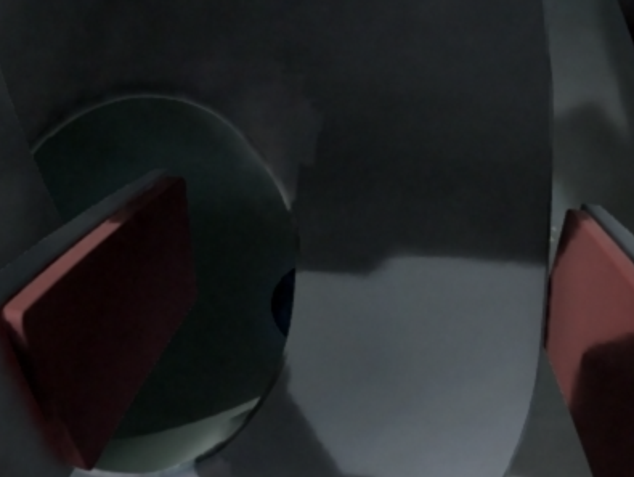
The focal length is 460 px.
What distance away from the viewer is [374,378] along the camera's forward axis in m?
0.067

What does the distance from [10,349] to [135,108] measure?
0.203ft

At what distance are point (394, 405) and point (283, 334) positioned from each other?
1.012ft

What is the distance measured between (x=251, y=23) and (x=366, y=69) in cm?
2.4

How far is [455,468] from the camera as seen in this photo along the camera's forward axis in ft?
0.210

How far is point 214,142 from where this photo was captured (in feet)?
0.343

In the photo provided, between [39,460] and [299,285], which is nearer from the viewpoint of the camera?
[39,460]

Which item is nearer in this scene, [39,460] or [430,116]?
[39,460]

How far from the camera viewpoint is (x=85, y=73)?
0.274ft

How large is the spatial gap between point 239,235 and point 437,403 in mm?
162

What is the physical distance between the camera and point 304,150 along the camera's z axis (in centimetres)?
7.5

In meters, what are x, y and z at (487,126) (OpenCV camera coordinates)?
(0.028, -0.019, 0.072)

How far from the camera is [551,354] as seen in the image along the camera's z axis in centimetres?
6.6

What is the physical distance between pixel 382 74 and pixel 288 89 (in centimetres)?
1.6

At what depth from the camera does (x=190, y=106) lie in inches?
3.29

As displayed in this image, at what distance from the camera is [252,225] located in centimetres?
20.9

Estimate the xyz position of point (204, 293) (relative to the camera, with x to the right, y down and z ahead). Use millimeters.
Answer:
(-55, 26, 221)

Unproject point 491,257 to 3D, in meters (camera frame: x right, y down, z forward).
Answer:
(0.027, 0.003, 0.068)

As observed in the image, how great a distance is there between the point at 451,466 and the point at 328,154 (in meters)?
0.053

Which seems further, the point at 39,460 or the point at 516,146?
the point at 516,146

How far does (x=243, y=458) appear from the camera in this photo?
0.068 metres
